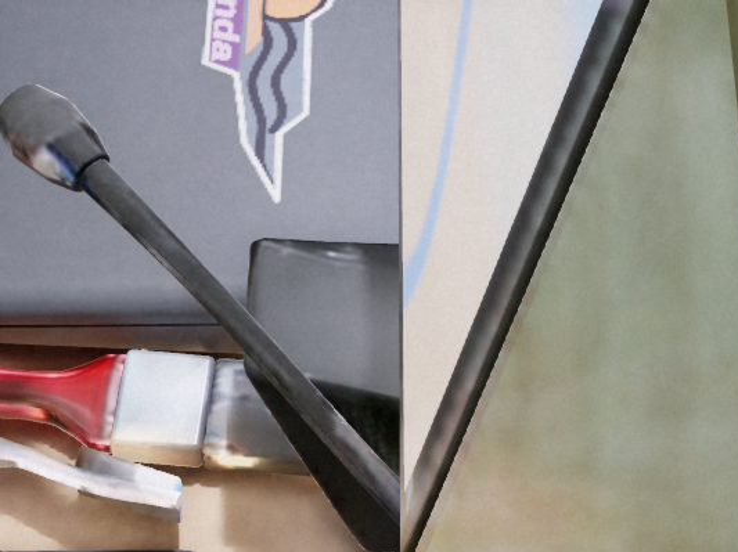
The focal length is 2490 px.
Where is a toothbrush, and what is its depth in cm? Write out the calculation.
Pixel: (108, 472)
Edge pixels: (86, 496), (99, 451)
Apparent span = √((99 - 86)² + (496 - 451)²) = 47 px
True span ≈ 1.5 cm
Depth = focal length · true span / apparent span = 2490 · 1.5 / 47 = 79.5 cm
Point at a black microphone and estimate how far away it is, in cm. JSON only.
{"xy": [72, 166], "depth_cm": 71.5}
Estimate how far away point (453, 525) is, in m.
0.576
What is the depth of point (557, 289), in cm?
50.1
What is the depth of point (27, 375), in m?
0.789
